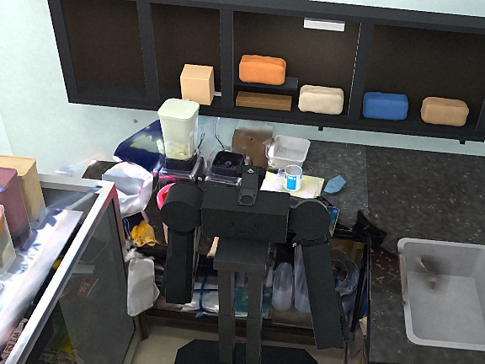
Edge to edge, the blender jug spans 0.15 m.
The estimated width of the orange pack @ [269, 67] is 0.11 m.
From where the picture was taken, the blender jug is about 2.43 m away.
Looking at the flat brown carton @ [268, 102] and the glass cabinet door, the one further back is the flat brown carton.
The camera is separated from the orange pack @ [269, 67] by 2.39 m.
